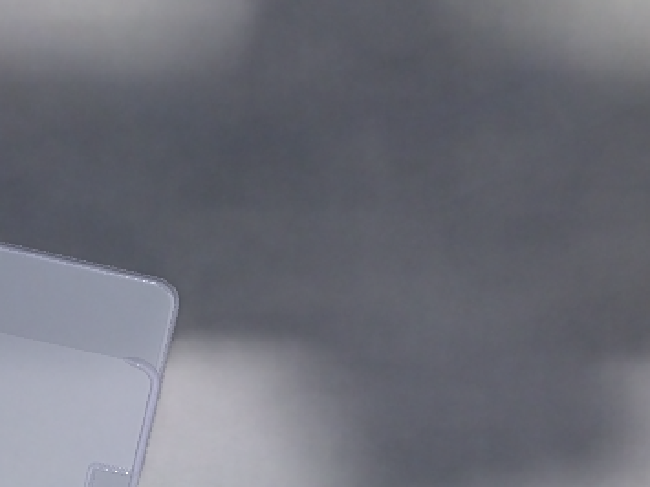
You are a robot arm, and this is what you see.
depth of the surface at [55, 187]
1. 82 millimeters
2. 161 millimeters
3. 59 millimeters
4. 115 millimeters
2.
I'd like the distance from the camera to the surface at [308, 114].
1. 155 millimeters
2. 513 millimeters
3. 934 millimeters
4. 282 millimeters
1.
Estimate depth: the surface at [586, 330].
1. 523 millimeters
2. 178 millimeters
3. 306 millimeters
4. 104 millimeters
2.
